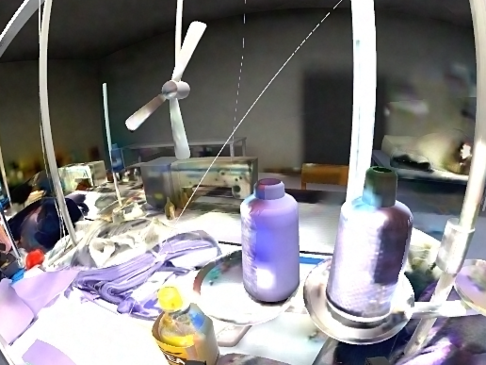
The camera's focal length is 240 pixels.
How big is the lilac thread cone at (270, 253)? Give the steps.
Physical span ≈ 12.1 cm
Opposite edges: (268, 178), (272, 301)
Apparent span = √((272 − 268)² + (301 − 178)²) = 123 px
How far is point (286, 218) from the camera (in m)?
0.206
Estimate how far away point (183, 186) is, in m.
1.054
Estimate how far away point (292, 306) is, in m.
0.247
